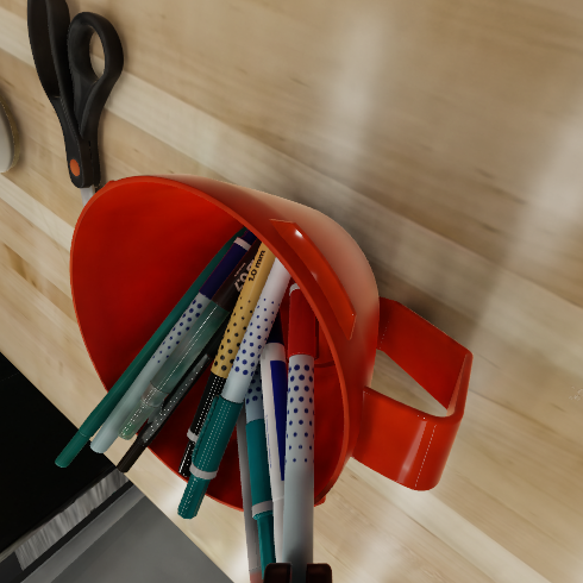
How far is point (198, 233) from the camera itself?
7.41 inches

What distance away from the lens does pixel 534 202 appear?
123 millimetres

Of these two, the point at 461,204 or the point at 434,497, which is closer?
the point at 461,204

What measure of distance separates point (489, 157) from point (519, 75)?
2.7cm

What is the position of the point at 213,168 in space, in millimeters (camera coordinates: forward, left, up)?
(201, 43, 70)

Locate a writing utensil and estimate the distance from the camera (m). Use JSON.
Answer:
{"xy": [152, 392], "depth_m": 0.163}

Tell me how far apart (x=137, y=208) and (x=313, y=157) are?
82 millimetres

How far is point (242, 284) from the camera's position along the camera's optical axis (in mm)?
166

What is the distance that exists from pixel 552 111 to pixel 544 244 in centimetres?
4.6

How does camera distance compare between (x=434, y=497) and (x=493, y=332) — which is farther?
(x=434, y=497)

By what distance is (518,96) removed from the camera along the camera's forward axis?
0.12 metres

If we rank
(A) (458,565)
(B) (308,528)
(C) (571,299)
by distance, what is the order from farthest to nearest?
(A) (458,565), (C) (571,299), (B) (308,528)

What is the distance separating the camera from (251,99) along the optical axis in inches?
6.84

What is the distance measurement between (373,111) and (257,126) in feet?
0.20

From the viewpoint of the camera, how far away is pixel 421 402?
17.6 centimetres

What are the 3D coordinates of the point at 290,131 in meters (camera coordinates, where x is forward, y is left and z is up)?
(0.168, -0.001, 0.077)

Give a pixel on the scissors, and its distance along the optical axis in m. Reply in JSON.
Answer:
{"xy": [82, 99], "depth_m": 0.226}

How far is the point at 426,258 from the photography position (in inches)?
5.96

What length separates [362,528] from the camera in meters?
0.23

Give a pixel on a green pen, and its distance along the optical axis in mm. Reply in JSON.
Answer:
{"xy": [75, 443], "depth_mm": 166}
